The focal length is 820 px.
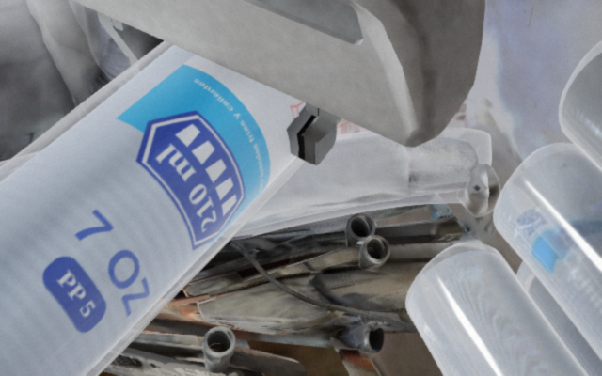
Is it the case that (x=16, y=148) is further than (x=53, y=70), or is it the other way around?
(x=53, y=70)

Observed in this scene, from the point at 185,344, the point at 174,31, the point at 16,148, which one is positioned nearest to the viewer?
the point at 174,31

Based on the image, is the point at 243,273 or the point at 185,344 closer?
the point at 185,344

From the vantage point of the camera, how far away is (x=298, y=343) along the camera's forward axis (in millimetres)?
823

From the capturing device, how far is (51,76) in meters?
1.032

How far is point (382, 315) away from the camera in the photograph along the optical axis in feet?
2.572

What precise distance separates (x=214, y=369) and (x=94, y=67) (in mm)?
376

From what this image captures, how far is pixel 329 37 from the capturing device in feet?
0.875

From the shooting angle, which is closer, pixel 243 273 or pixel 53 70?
pixel 243 273

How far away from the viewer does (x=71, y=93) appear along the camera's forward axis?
1.019 m

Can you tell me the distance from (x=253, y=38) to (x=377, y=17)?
0.064m

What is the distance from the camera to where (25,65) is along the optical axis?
3.409 feet

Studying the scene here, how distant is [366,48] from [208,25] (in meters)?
0.067

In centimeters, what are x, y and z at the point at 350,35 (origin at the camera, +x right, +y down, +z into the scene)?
(1.6, -4.9, 26.5)

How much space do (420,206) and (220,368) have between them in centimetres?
31.5

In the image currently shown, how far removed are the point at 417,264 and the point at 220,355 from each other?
22.8cm

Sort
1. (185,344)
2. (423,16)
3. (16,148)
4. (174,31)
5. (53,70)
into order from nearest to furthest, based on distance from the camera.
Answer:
(423,16), (174,31), (185,344), (16,148), (53,70)

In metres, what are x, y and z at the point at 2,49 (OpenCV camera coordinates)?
(-0.387, -0.180, 1.064)

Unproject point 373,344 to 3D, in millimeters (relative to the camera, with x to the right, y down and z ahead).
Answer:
(69, 149, 783)

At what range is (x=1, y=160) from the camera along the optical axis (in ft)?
3.003

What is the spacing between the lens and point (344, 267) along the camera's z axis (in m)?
0.818

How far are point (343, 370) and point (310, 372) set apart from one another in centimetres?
7.3

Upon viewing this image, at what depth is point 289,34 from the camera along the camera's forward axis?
10.89 inches
